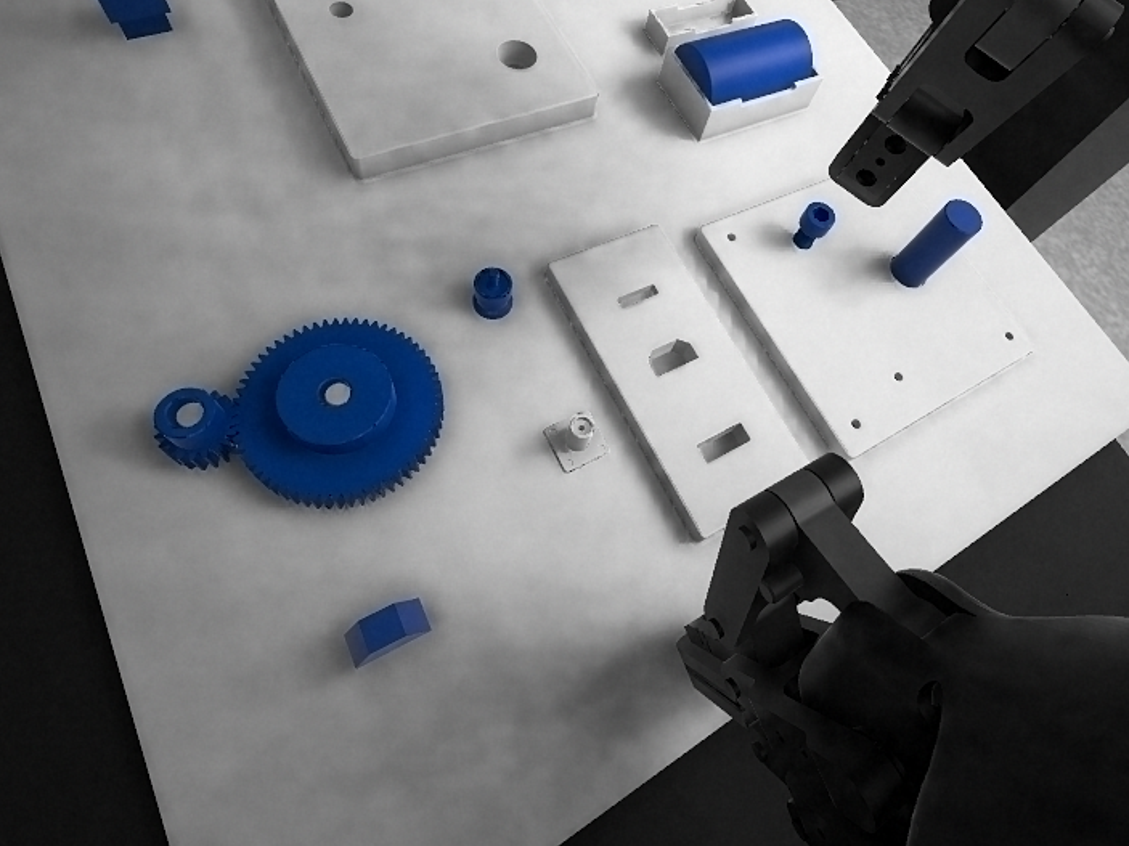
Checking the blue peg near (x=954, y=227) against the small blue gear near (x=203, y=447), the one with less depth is the small blue gear.
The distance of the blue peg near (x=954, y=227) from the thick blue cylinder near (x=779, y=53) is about 4 inches.
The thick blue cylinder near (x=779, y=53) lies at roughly 12 inches from the camera.
